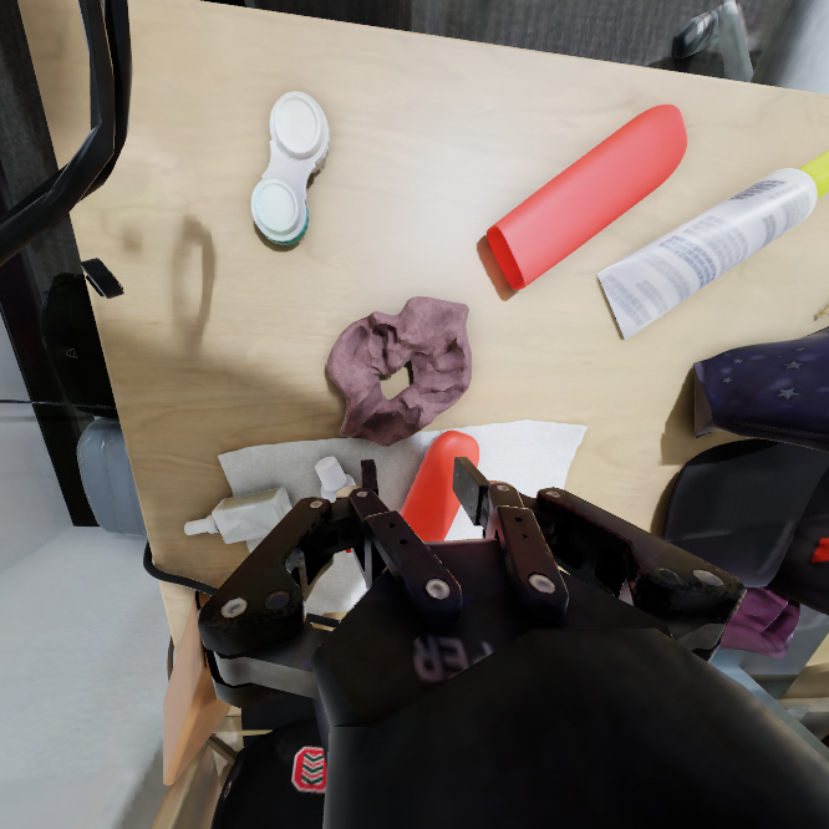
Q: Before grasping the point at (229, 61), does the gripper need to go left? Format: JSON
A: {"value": true}
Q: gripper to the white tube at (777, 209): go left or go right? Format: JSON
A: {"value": "right"}
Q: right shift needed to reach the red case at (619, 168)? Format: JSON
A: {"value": true}
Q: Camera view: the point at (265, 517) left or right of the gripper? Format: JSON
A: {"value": "left"}
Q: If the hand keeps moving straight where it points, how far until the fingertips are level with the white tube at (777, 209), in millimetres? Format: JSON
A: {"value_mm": 26}
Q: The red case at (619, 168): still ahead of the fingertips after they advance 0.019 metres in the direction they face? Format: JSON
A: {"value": true}
